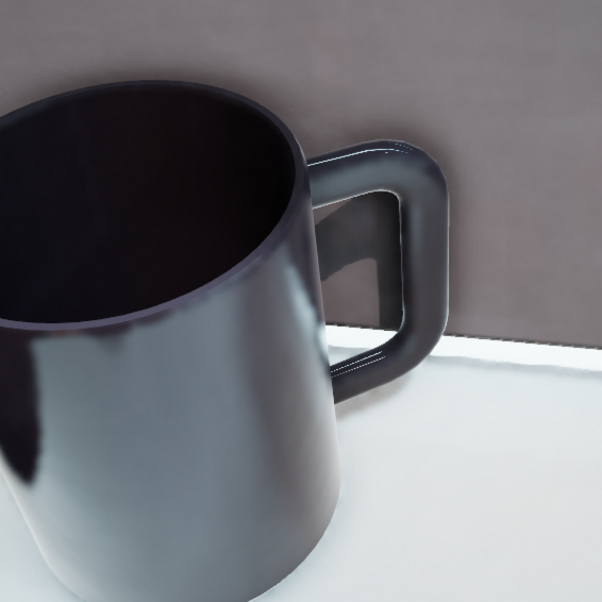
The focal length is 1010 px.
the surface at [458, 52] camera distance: 8 inches
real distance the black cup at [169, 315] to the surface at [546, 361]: 6 inches
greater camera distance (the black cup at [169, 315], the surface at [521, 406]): the surface at [521, 406]
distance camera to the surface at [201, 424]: 7 inches
